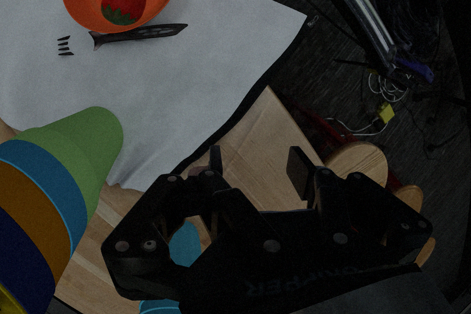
Input: How far is the red toy fruit @ (126, 6) from where the fingertips are? Reply in plain English.
Output: Estimated at 0.172 m.
Input: How far is pixel (40, 30) from where the fingertips are? Reply in plain English.
Output: Estimated at 0.277 m.
Input: How far is pixel (128, 167) from where the fingertips are? Reply in plain English.
Output: Estimated at 0.173 m.
Input: How far is pixel (203, 83) from where the fingertips are? Reply in plain English.
Output: Estimated at 0.124 m.
